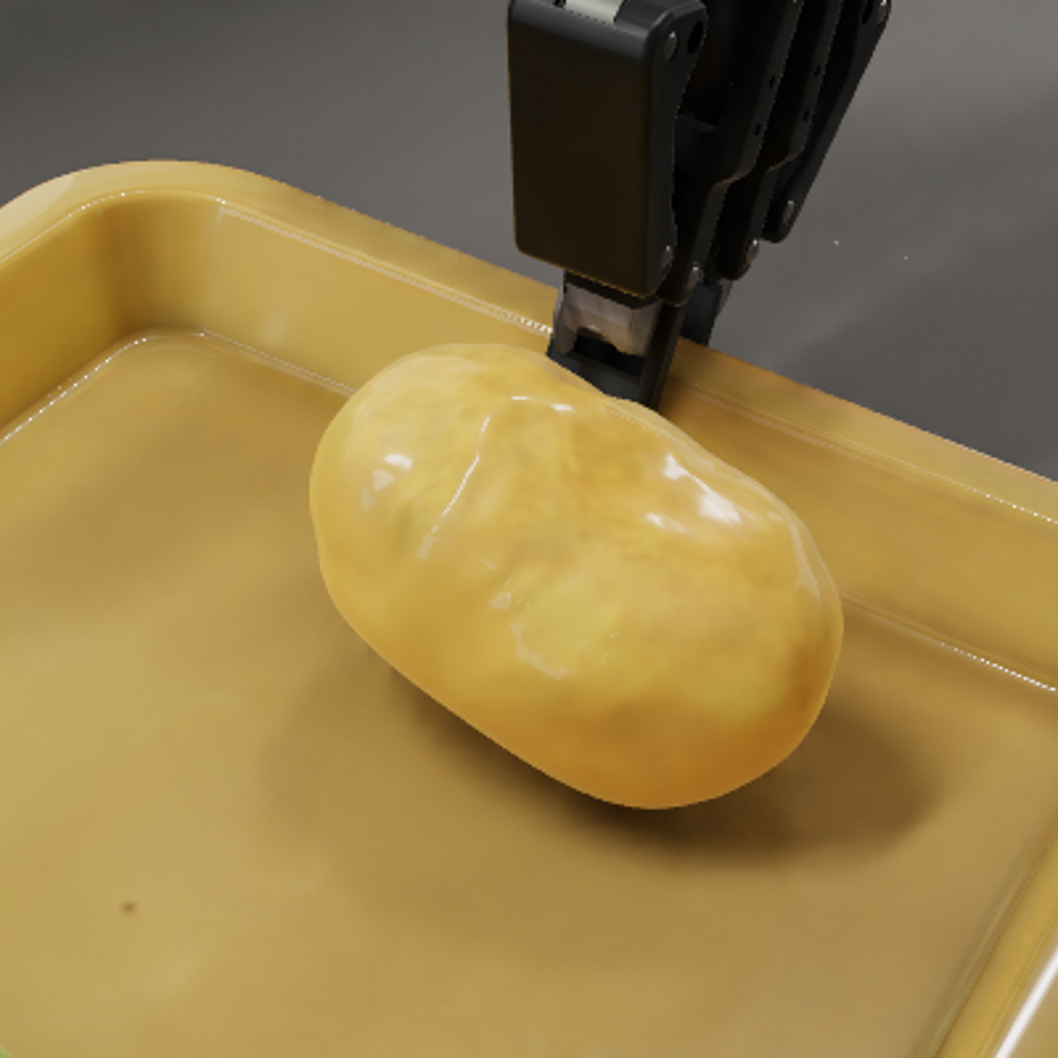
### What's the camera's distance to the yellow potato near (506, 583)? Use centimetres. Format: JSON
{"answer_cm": 37.5}

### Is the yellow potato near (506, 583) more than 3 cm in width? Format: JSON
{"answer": true}

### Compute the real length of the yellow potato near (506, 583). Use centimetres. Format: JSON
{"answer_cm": 9.1}

